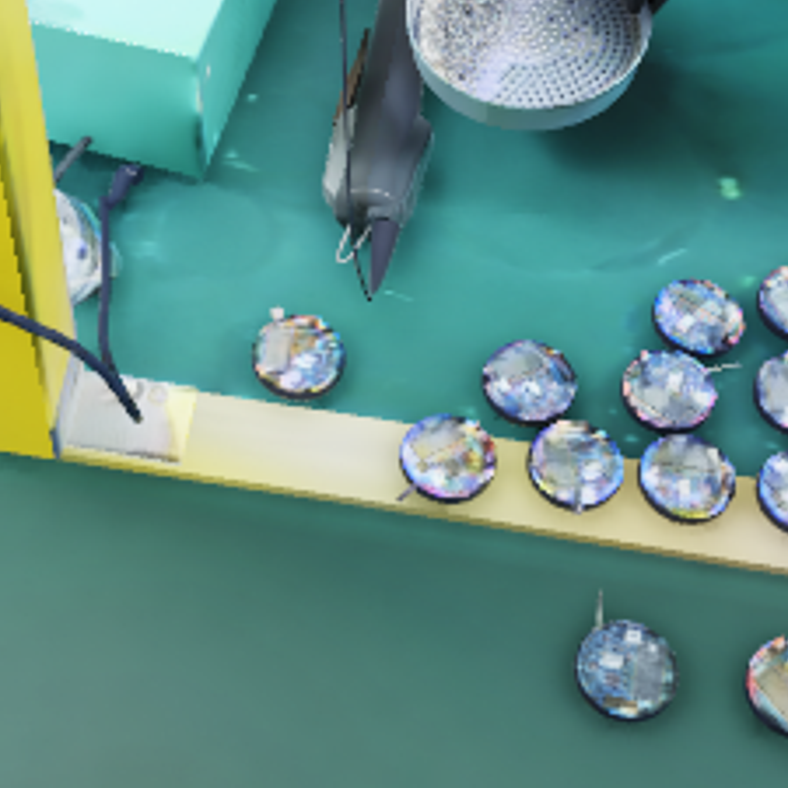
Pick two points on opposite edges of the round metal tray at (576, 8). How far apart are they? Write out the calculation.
Actual span ≈ 12.0 cm
Opposite edges: (409, 28), (651, 28)
Span in the image = 651 - 409 = 242 px
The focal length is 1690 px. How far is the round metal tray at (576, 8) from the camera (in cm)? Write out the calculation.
Distance = focal length * actual span / span in the image = 1690 * 12.0 / 242 = 83.8 cm
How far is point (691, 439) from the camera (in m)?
0.801
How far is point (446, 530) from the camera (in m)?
0.789
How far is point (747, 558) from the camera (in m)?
0.780
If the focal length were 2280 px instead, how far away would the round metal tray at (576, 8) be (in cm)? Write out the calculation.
Distance = focal length * actual span / span in the image = 2280 * 12.0 / 242 = 113.1 cm
